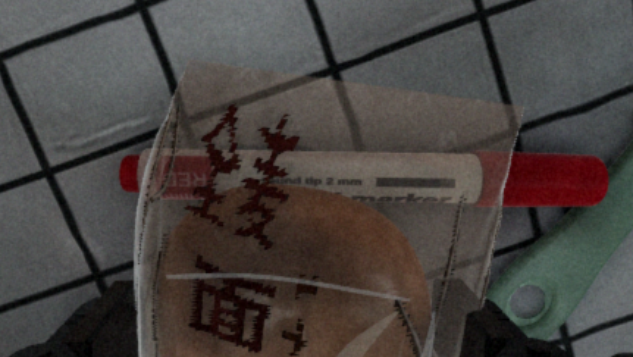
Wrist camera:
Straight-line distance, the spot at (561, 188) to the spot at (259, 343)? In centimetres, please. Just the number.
9.7
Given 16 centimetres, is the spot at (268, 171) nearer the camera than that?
Yes
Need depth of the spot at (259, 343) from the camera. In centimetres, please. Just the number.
10.8
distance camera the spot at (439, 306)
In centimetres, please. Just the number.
11.2
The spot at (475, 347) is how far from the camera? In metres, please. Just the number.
0.113
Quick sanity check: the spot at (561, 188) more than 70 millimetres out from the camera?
Yes
